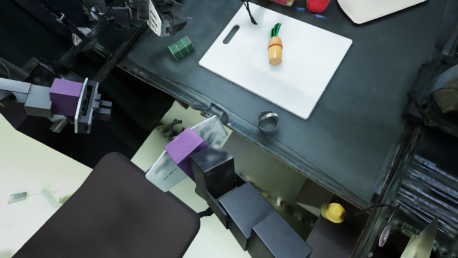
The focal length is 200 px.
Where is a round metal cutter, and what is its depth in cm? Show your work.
Location: (263, 113)
Opposite edges: (268, 110), (268, 134)
Apparent size = 134 − 110 = 24 px
Real size ≈ 6.3 cm
Depth = focal length × real size ÷ apparent size = 200 × 6.3 ÷ 24 = 52.5 cm
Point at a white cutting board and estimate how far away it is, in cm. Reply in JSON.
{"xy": [294, 85], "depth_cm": 55.1}
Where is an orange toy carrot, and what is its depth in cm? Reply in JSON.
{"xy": [277, 26], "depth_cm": 58.7}
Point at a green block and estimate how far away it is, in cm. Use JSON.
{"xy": [180, 48], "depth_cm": 60.9}
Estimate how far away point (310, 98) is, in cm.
53.3
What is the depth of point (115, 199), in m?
0.708
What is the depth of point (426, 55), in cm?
52.9
